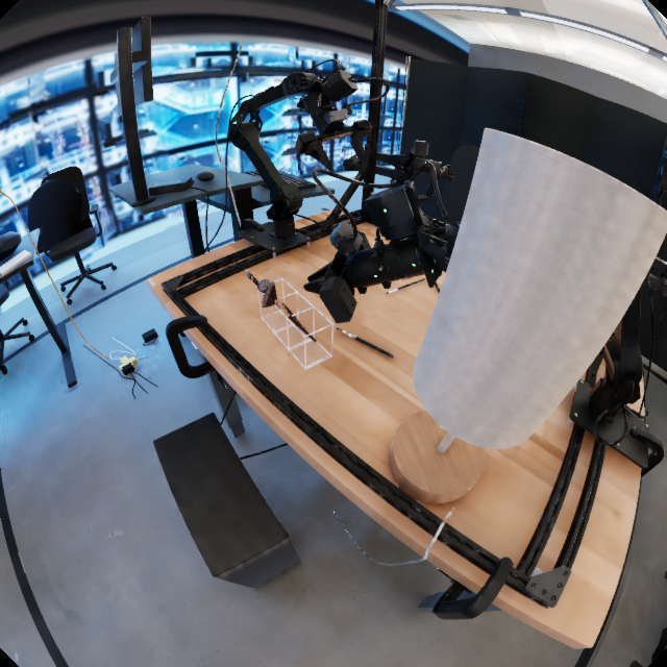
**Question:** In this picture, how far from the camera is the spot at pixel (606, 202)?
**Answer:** ~111 mm

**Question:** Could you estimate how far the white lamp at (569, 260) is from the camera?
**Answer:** ~140 mm

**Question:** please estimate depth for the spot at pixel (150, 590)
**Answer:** ~777 mm

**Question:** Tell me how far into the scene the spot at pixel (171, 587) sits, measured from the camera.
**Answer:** ~807 mm

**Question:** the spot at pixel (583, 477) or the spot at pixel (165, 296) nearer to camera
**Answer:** the spot at pixel (583, 477)

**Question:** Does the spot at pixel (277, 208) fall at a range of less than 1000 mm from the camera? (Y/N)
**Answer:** Y

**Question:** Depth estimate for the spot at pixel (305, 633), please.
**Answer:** ~740 mm

